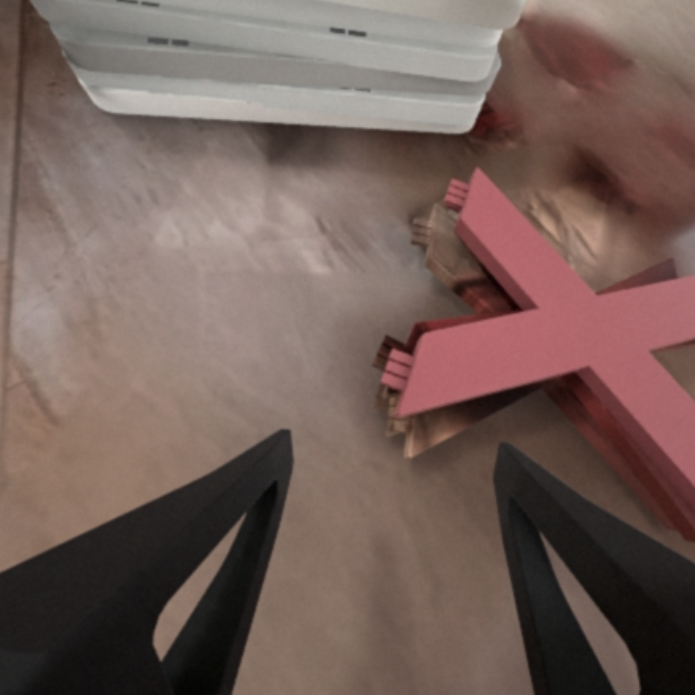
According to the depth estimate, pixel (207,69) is 23.1 cm from the camera.
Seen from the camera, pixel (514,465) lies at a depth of 9.0 cm.
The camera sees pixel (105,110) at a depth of 25.8 cm.
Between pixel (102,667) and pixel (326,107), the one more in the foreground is pixel (102,667).
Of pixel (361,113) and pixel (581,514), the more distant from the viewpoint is pixel (361,113).
